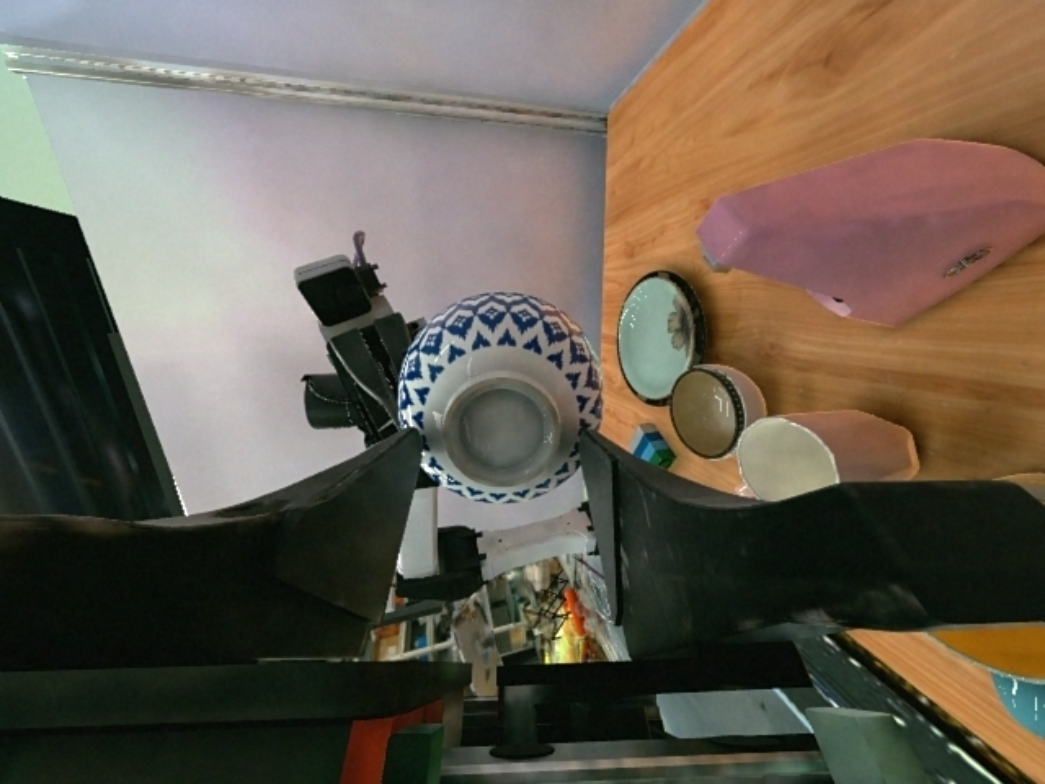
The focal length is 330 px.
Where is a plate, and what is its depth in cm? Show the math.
Position in the image: (653, 317)
Opposite edges: (657, 277), (657, 398)
Size in pixels = 398 - 277 = 121 px
Actual size ≈ 19.4 cm
Distance from the camera = focal length * actual size / size in pixels = 330 * 19.4 / 121 = 52.9 cm
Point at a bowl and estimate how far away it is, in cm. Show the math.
Position in the image: (714, 436)
Opposite edges: (707, 369), (707, 458)
Size in pixels = 458 - 369 = 89 px
Actual size ≈ 11.2 cm
Distance from the camera = focal length * actual size / size in pixels = 330 * 11.2 / 89 = 41.5 cm
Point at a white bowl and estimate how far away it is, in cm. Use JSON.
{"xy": [735, 376], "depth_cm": 36.7}
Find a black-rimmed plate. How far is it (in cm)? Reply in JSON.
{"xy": [689, 296], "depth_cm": 46.4}
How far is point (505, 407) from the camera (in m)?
0.135
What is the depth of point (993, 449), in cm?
23.4
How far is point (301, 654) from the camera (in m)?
0.072
